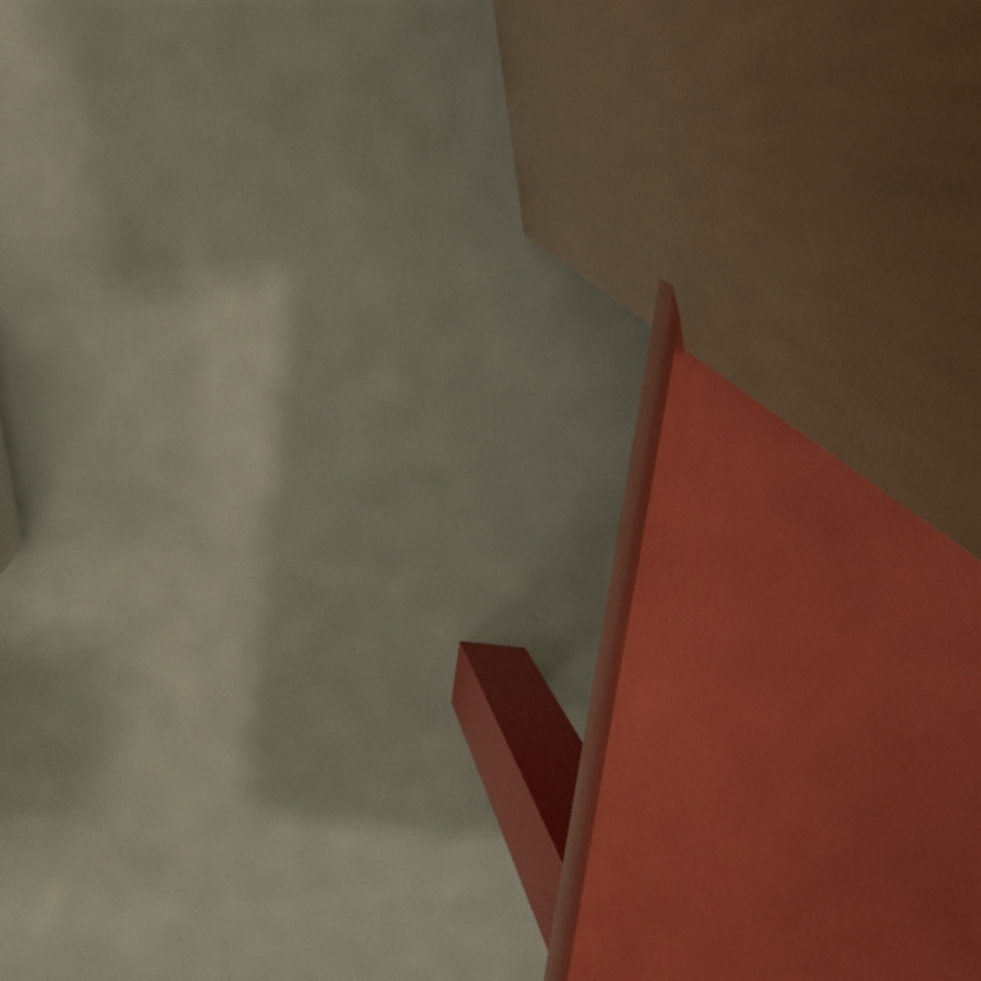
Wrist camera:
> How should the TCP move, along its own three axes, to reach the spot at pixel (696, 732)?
0.098 metres right; 0.156 metres down; 0.325 metres forward
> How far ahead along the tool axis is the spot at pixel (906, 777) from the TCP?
0.325 metres
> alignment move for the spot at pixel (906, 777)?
0.163 metres right; 0.171 metres down
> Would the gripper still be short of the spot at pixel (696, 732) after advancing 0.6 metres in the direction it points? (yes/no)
No
